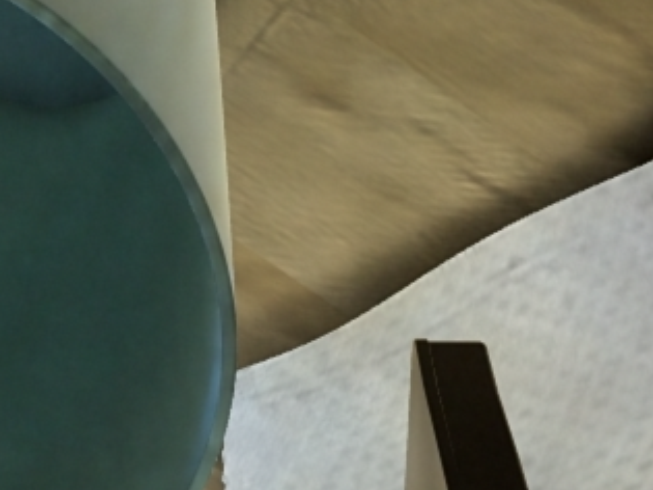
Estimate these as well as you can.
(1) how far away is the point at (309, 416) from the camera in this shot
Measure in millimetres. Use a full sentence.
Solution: From the viewpoint of this photo, the point at (309, 416) is 326 millimetres away.
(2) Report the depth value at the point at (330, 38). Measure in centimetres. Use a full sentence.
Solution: Seen from the camera, the point at (330, 38) lies at a depth of 31.4 centimetres.
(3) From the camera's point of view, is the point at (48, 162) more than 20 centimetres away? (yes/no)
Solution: Yes.
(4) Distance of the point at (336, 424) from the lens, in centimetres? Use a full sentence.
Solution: The depth of the point at (336, 424) is 32.6 centimetres.
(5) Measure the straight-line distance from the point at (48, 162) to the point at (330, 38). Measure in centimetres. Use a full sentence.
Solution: The real-world distance between the point at (48, 162) and the point at (330, 38) is approximately 5.1 centimetres.
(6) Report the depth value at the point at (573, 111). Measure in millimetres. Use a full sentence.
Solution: From the viewpoint of this photo, the point at (573, 111) is 317 millimetres away.
